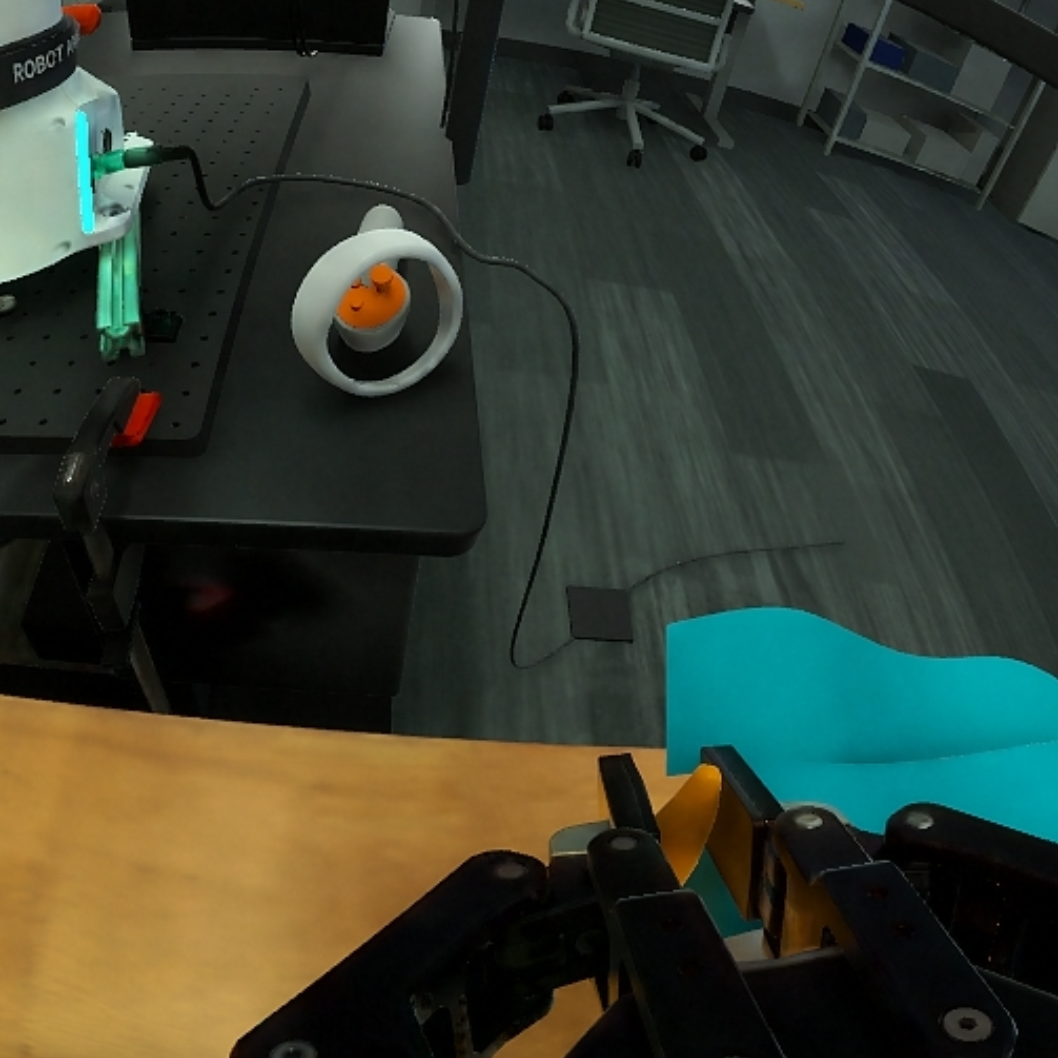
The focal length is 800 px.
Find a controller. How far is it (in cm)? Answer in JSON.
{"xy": [339, 285], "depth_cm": 37.4}
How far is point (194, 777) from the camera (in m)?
0.29
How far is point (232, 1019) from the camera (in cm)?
23.7
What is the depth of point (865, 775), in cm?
18.5
